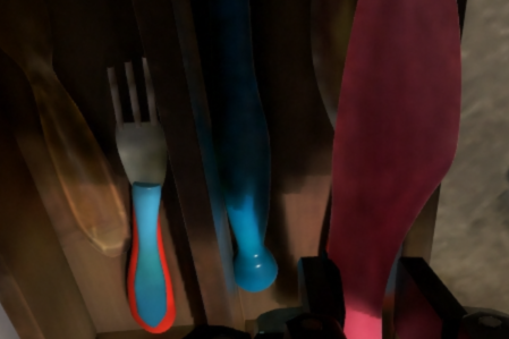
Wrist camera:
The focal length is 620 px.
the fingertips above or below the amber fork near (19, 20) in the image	below
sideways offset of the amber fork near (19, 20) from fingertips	3.9 inches to the left
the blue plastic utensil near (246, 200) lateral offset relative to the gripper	1.2 inches to the left
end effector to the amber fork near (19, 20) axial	1.5 inches
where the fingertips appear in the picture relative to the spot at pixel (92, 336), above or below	above
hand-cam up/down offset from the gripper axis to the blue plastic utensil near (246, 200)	0.3 inches up
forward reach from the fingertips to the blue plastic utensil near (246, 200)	2.3 inches
